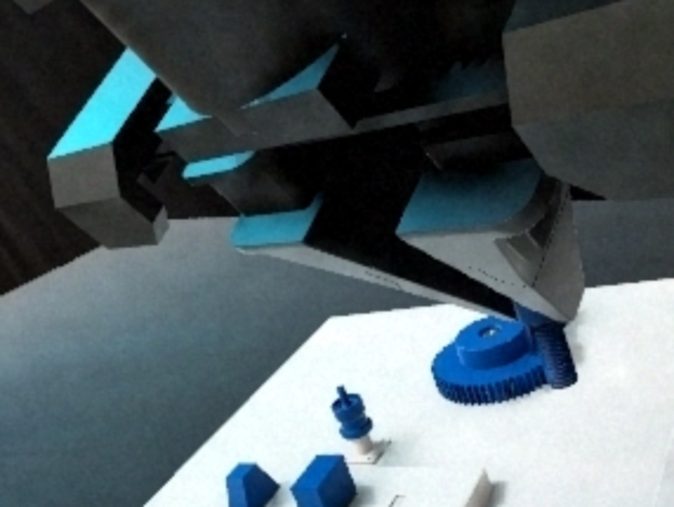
The distance separating point (76,199) and the small blue block @ (241,494) is roughly 15.7 centimeters.
Measured from the camera, the farther of the small blue block @ (241,494) and point (196,387) is point (196,387).
Checking point (34,67) against point (76,199), the farther from the camera turns out to be point (34,67).
As the crow flies, point (34,67) to point (196,387) is 165.8 centimeters.
Point (102,67) has a depth from the camera of 174.3 centimeters.
